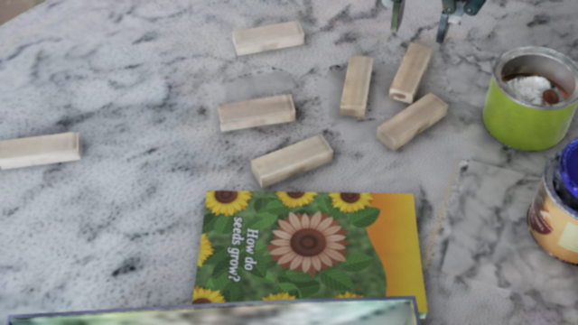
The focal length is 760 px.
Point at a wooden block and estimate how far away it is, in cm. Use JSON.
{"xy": [416, 68], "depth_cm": 79.5}
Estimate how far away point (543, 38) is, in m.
0.847
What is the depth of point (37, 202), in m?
0.705
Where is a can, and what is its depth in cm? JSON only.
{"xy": [518, 125], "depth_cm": 71.6}
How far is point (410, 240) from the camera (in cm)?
66.3
